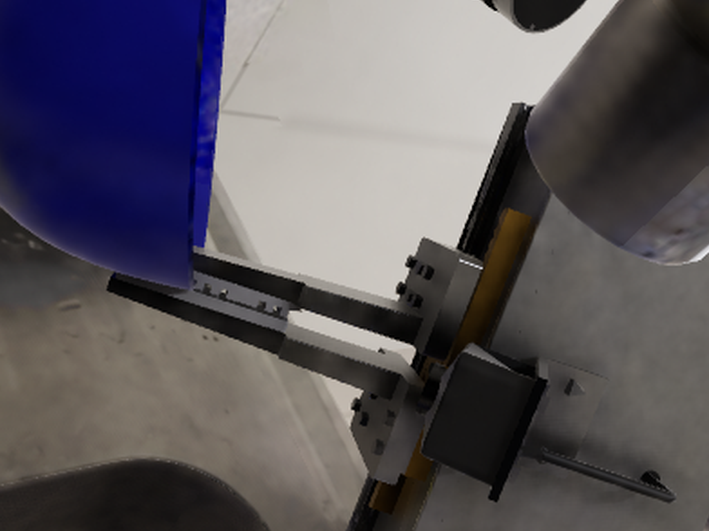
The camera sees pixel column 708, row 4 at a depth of 6.1 cm.
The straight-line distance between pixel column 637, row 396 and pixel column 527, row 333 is 3.4 cm.
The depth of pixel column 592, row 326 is 19.0 cm.
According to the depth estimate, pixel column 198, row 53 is 14.0 cm from the camera.
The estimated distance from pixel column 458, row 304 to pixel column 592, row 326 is 3.3 cm.
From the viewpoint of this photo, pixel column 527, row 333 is 18.8 cm away.
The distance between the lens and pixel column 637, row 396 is 19.5 cm.
